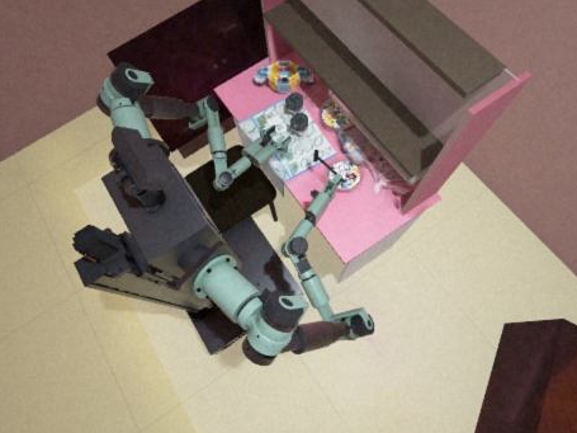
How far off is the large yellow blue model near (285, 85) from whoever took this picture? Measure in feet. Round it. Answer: 5 feet from the camera.
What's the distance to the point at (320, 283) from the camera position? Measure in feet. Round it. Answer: The camera is 3 feet from the point at (320, 283).
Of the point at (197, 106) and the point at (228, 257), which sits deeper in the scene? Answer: I'd go with the point at (197, 106).
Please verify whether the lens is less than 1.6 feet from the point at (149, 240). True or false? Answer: false
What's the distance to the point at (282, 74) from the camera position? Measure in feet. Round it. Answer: About 5 feet from the camera.
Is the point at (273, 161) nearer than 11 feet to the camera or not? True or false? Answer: true
